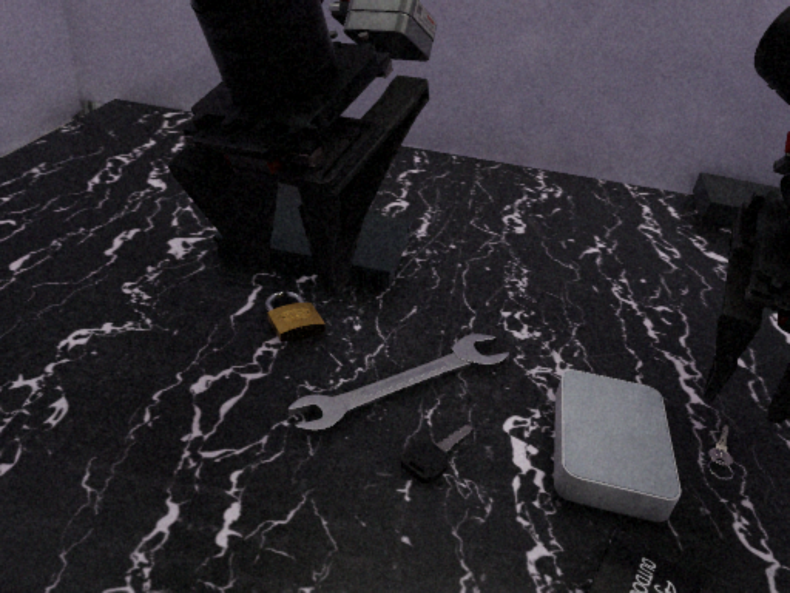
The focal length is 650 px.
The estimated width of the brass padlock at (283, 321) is 4 cm.
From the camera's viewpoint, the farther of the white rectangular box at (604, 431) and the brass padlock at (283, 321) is the brass padlock.
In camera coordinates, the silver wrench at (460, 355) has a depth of 49 cm.
